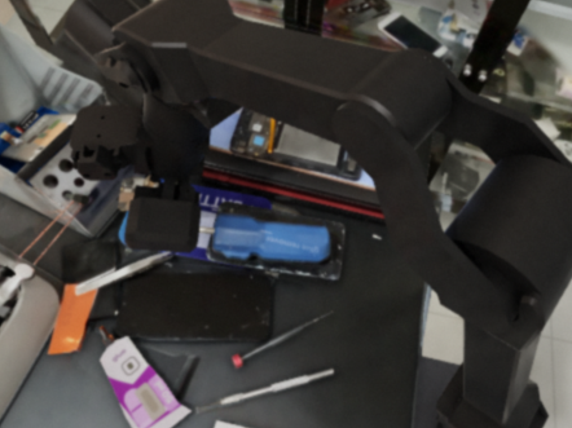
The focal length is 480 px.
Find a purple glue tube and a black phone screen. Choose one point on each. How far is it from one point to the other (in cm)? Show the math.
Purple glue tube: pixel (148, 406), depth ≈ 48.7 cm
Black phone screen: pixel (206, 304), depth ≈ 55.3 cm
Difference across the image ≈ 9.6 cm
Depth difference = 55.3 - 48.7 = 6.6 cm
Distance = sqrt(difference across the image^2 + depth difference^2) = sqrt(9.6^2 + 6.6^2) = 11.6 cm
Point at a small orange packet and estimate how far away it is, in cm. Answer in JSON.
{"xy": [69, 326], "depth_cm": 52.3}
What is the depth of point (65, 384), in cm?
50.3
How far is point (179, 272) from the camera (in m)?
0.568
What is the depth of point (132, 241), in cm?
41.4
